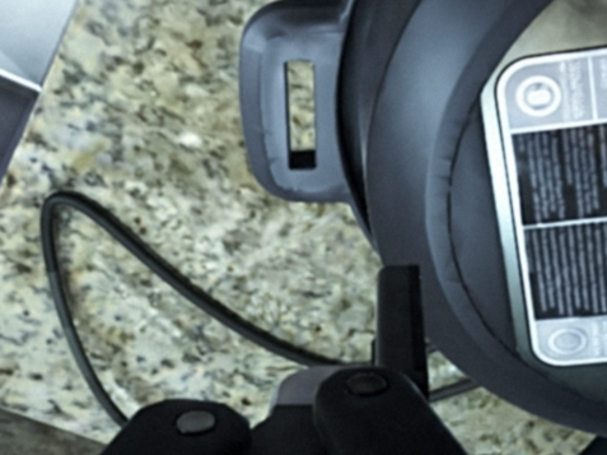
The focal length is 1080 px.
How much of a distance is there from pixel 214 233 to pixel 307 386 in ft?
1.567

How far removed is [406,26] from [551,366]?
0.395 ft

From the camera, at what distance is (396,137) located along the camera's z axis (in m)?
0.291

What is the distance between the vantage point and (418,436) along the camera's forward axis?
0.112 metres

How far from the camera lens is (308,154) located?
0.360 metres

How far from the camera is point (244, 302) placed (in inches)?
25.14

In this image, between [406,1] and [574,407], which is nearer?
[406,1]

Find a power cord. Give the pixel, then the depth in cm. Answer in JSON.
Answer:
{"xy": [83, 357], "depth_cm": 64.2}

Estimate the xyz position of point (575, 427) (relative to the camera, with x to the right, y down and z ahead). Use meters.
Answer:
(0.090, 0.066, 0.358)

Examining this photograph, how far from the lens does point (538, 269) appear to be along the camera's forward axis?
0.307 meters

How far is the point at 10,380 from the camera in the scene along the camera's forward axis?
2.238ft

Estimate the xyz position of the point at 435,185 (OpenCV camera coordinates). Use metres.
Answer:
(0.036, -0.011, 0.293)

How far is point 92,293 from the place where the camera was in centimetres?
63.9

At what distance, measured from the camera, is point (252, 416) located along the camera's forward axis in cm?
69.4

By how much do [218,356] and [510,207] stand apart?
0.393 metres
